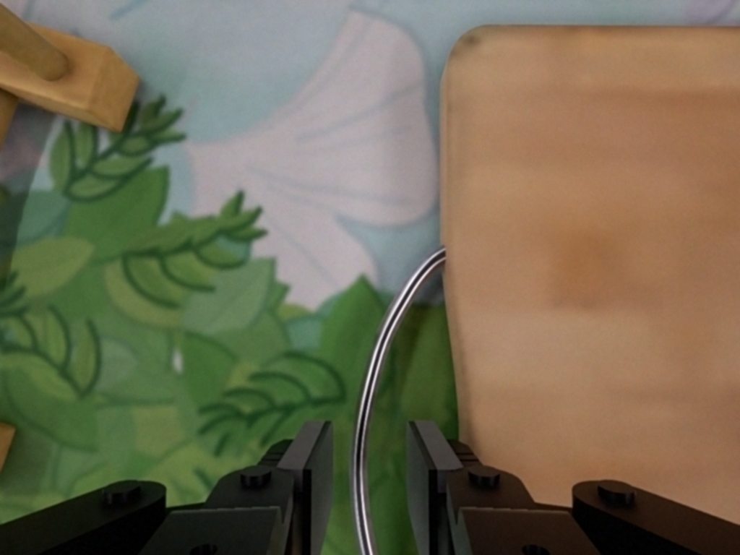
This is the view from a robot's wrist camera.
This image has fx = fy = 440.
Which is the more faraway one, the surface at (472, 479) or the surface at (527, 49)?
surface at (527, 49)
Please give distance of the surface at (527, 49) from the surface at (472, 479). In mm, please.
111
What's the distance to the surface at (676, 302) from the camera position in mm?
116
I'd like to know the distance between the surface at (655, 97) and the surface at (237, 371). In mm, please.
142
How far off is the surface at (665, 222) from whoever took this picture in mm?
117
Can you tell how far the surface at (237, 371) is from the camera in mm?
132
Let me know the depth of the surface at (655, 97). In mm, please.
119
How far does the surface at (441, 347) lie from the point of view of this shot in mm?
132
